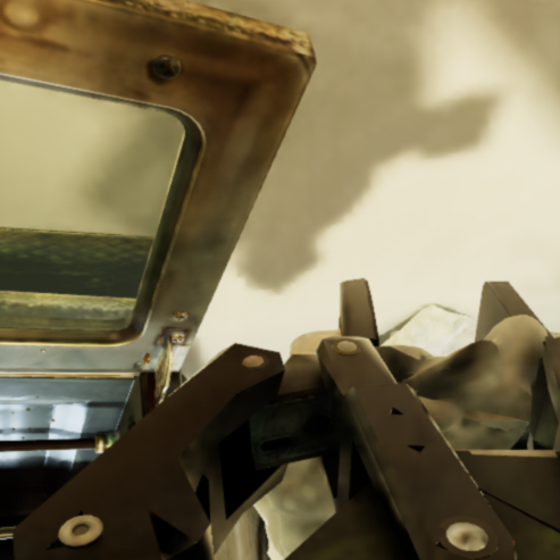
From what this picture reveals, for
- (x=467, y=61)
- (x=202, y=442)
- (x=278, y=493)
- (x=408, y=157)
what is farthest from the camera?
(x=408, y=157)

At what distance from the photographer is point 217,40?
181mm

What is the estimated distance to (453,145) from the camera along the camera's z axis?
1.067 ft

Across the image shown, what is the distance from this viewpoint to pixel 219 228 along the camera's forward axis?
24.5 cm

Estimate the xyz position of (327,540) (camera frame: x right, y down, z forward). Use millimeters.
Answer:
(6, 34, 81)

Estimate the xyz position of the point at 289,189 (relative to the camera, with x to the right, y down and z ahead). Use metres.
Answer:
(0.005, -0.047, 0.334)

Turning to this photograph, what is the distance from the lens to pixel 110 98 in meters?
0.193

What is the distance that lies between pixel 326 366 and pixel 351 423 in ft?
0.067

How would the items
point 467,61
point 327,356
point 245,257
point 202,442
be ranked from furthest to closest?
point 245,257
point 467,61
point 327,356
point 202,442

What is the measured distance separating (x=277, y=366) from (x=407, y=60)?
0.661ft

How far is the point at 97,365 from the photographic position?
0.311 metres

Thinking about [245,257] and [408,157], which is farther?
[245,257]

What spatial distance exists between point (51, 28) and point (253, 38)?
0.172 feet

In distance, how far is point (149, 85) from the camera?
0.189 m

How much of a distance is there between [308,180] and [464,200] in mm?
99

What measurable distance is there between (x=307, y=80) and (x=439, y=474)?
5.66 inches

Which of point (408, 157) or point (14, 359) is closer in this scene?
point (14, 359)

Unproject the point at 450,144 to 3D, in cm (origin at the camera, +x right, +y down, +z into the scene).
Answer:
(8.8, -6.9, 32.4)

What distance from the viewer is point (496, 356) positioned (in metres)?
0.121

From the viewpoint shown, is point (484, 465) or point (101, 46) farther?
point (101, 46)

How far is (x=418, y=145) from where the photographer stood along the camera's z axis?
1.055ft

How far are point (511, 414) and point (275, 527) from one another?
0.275ft

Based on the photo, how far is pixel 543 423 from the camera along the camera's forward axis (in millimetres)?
127
